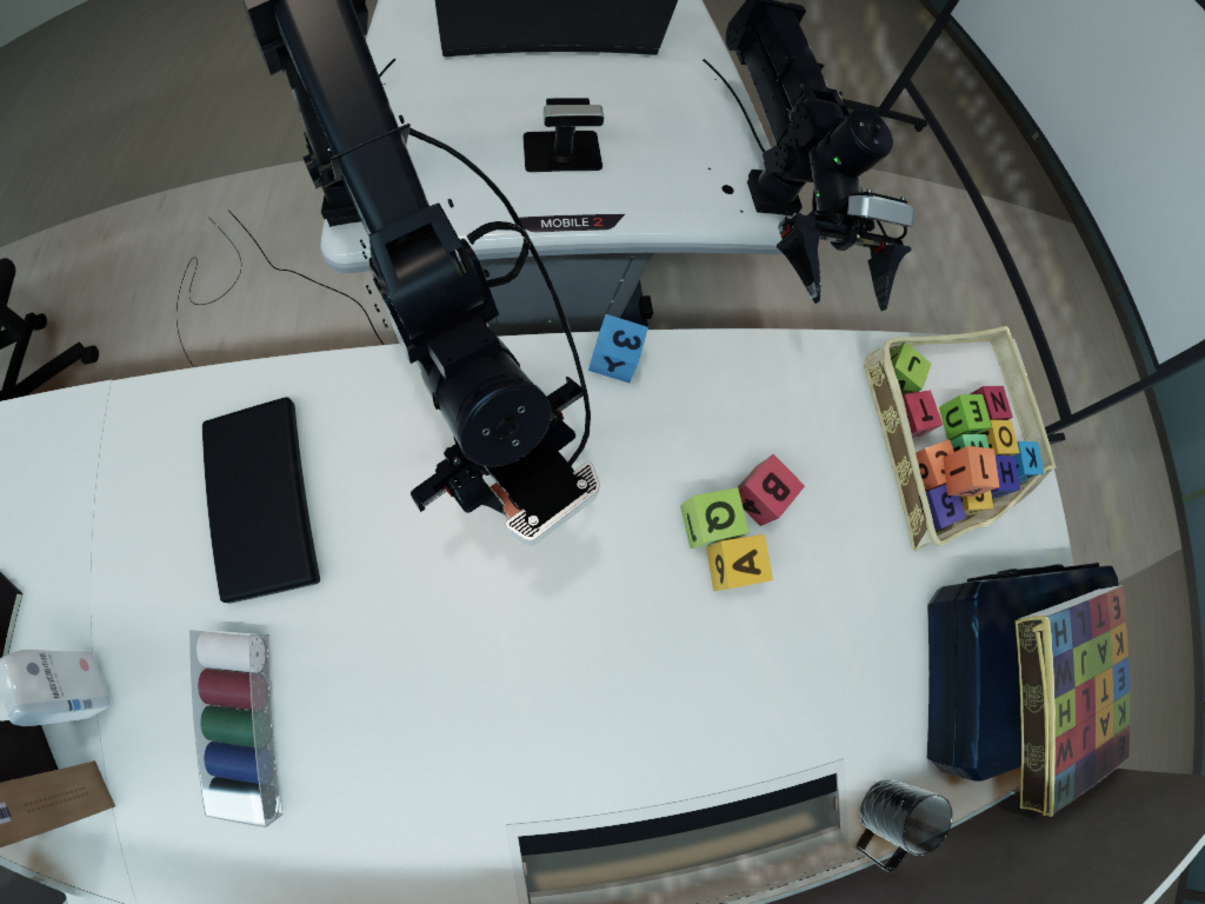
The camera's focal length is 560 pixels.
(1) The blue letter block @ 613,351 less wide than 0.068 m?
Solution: yes
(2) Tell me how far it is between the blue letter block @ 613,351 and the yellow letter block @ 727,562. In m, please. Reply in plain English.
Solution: A string stretched from the blue letter block @ 613,351 to the yellow letter block @ 727,562 would measure 0.250 m.
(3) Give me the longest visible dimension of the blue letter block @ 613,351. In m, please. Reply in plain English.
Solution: Tip to tip, the blue letter block @ 613,351 measures about 0.070 m.
